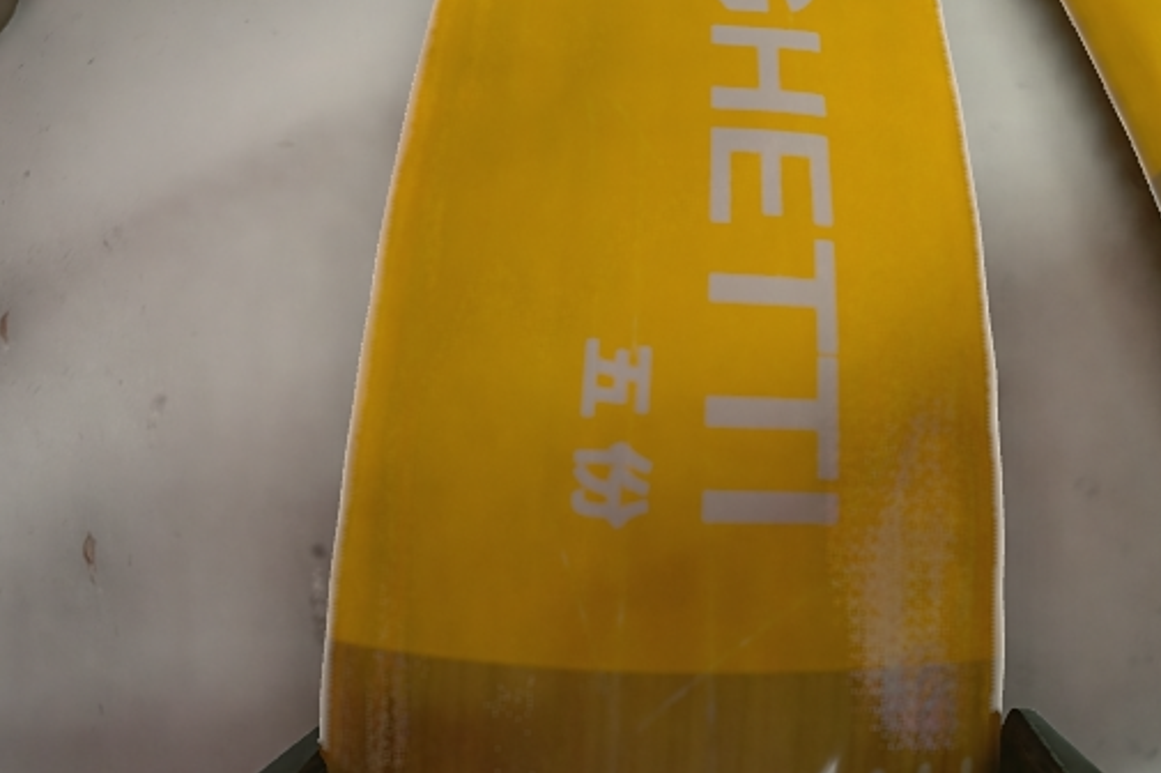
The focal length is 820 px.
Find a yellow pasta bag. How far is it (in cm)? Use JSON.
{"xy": [741, 758], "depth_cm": 7.4}
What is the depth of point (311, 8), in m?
0.166
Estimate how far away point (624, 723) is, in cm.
7.4
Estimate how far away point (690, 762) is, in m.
0.074
